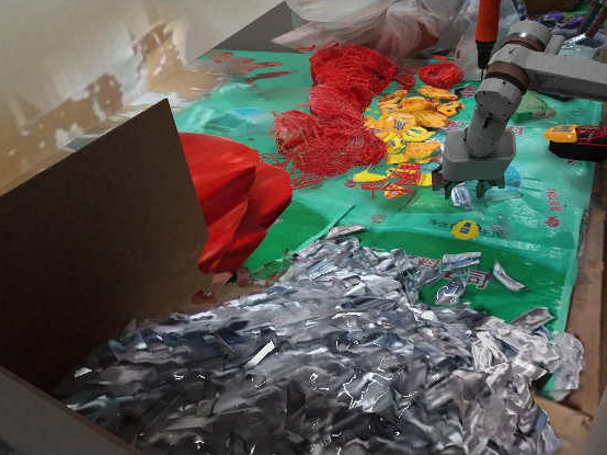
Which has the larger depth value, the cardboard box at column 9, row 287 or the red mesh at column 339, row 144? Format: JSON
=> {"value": "red mesh"}
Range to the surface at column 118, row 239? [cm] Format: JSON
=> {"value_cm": 59.1}
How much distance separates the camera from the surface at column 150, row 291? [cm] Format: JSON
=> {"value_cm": 65.4}
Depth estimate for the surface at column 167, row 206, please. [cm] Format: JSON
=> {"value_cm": 64.2}
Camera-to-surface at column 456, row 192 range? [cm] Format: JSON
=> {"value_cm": 89.3}
